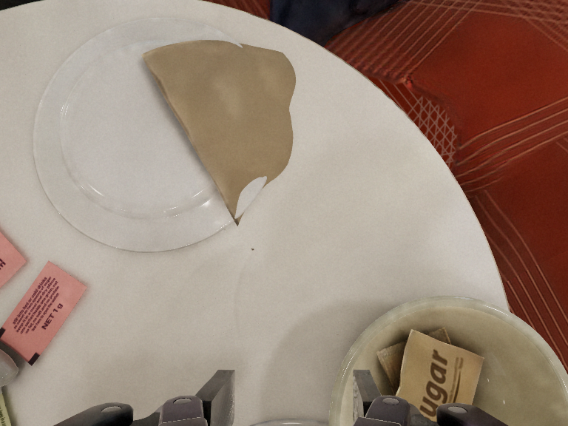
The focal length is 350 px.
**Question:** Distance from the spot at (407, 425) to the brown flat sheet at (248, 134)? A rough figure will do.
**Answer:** 21 cm

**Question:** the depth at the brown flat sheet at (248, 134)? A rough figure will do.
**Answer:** 26 cm

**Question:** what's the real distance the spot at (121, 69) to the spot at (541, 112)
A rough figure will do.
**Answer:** 58 cm

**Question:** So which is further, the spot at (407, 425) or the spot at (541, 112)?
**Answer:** the spot at (541, 112)

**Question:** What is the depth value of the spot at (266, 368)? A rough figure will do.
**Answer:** 25 cm

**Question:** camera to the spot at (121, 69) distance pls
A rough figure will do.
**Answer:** 28 cm

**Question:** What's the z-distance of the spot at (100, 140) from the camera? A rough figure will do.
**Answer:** 27 cm

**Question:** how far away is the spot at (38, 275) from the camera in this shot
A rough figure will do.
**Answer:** 27 cm

